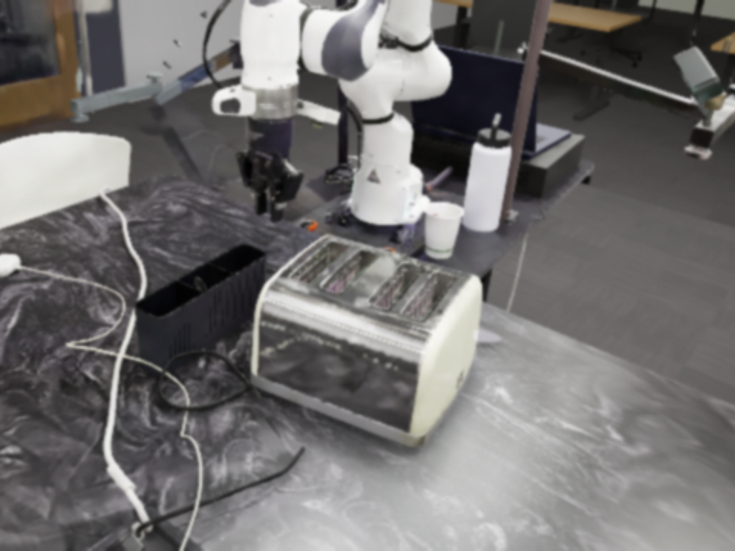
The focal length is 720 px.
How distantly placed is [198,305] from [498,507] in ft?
1.679

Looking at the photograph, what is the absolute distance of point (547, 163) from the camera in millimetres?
2002

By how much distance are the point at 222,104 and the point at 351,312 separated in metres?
0.382

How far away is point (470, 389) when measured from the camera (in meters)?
1.112

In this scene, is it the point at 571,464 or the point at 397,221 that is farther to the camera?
the point at 397,221

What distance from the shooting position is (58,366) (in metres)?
1.069

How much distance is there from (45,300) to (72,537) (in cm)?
53.4

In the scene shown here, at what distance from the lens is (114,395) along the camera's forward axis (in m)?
1.002

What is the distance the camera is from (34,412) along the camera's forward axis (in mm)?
978

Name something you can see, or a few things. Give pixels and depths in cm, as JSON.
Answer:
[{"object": "white paper cup", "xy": [443, 236], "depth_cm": 162.4}, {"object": "black basket", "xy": [235, 280], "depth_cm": 114.0}, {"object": "thick white power cable", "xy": [120, 476], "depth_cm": 83.6}, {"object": "white drinking bottle", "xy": [486, 199], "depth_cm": 175.4}, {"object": "laptop stand", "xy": [565, 159], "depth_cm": 211.2}]

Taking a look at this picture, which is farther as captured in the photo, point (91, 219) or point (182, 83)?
point (182, 83)

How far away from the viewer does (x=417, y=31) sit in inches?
58.84

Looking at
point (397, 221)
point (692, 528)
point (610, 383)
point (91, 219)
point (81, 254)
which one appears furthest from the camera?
point (397, 221)

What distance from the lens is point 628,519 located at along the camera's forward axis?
2.998 feet

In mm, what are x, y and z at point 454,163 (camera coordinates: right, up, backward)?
(249, 325, -2101)

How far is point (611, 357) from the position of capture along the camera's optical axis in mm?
1221

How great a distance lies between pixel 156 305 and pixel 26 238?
0.503 meters

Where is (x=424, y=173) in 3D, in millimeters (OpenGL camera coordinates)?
(167, 299, -2126)
